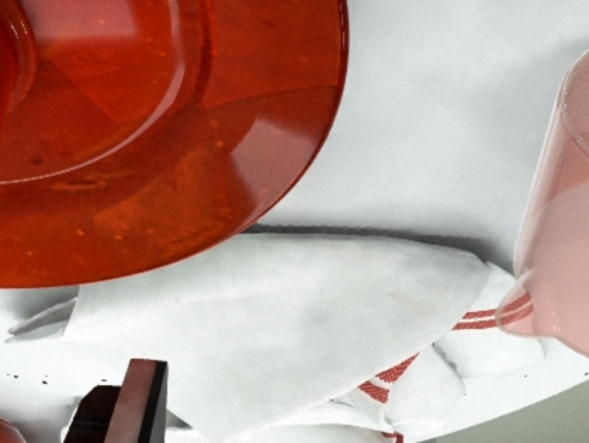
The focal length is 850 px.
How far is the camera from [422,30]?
260 millimetres

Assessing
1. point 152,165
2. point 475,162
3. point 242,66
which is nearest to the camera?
point 242,66

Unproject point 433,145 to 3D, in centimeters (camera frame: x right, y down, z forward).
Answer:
(5.0, -2.7, 30.9)

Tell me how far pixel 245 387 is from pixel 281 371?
0.029m

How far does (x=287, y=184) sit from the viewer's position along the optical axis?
0.872 ft

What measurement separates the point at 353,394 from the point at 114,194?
19.5 centimetres

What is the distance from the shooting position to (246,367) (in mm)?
404

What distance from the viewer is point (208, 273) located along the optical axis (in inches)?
13.83

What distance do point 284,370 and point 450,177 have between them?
12.4 cm

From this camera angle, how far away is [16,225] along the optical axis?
12.08 inches

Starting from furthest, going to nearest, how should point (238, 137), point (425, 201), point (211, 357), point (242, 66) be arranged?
point (211, 357) → point (425, 201) → point (238, 137) → point (242, 66)

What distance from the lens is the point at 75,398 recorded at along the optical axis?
53.7 centimetres

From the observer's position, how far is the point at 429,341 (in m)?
0.352

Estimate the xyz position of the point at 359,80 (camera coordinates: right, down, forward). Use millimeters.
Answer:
(21, -46, 279)

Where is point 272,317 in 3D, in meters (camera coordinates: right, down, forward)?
(-0.010, 0.043, 0.379)

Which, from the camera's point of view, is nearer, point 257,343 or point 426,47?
point 426,47

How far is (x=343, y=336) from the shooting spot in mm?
368

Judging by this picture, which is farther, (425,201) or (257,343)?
(257,343)

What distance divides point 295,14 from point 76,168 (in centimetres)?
11.6

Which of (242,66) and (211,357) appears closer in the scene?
(242,66)

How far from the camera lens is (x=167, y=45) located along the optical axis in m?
0.241

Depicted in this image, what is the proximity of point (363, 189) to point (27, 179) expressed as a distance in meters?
0.127

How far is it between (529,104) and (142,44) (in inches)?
5.19
